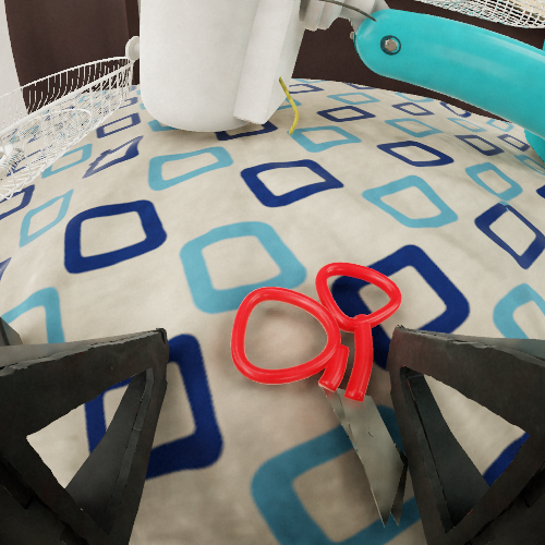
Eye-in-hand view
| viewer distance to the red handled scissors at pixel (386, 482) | 2 inches |
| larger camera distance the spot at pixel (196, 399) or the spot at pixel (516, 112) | The spot at pixel (516, 112) |
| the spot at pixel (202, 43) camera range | 5 inches |
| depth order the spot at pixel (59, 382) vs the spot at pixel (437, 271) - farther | The spot at pixel (437, 271) |
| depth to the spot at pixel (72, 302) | 4 inches |
